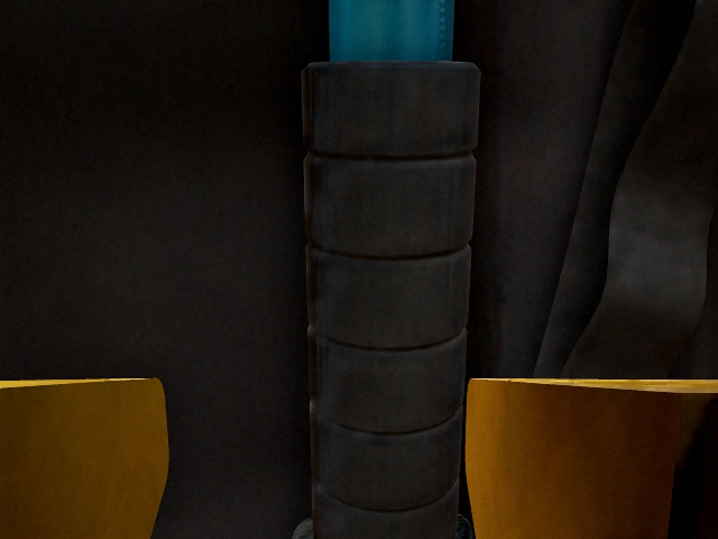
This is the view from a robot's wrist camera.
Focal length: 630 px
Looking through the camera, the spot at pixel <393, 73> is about 7.6 cm away.
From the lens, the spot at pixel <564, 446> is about 4.2 cm away.
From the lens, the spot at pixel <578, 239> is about 11.3 cm away.
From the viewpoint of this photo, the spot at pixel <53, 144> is 9.5 cm away.
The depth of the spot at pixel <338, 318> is 8.8 cm.
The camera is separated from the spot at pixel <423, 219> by 8.2 cm.
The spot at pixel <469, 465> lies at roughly 8.6 cm from the camera.
